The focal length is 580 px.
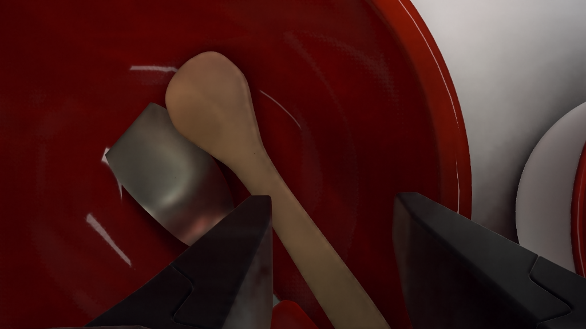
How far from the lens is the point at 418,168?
0.148 meters

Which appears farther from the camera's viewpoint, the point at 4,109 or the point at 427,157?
the point at 4,109

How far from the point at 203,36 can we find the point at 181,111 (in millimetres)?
26

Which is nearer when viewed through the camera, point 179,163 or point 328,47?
point 328,47

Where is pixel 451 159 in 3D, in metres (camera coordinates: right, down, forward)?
(0.037, -0.001, 0.136)

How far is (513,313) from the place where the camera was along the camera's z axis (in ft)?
0.213

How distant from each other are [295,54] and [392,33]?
4.7 cm

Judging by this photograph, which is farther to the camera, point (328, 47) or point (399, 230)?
point (328, 47)

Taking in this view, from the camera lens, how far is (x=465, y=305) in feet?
0.253

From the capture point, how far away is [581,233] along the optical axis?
108 mm

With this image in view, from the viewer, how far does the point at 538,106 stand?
0.613ft

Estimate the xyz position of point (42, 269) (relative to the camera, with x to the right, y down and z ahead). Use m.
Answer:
(-0.080, 0.034, 0.187)

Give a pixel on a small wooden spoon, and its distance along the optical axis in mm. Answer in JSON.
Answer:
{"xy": [214, 110], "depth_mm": 181}

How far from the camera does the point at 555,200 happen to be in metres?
0.138

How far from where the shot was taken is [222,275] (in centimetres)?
7.3

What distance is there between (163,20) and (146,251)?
0.256ft

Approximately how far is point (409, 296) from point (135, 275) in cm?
12.4

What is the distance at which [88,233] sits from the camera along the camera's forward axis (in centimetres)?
19.8
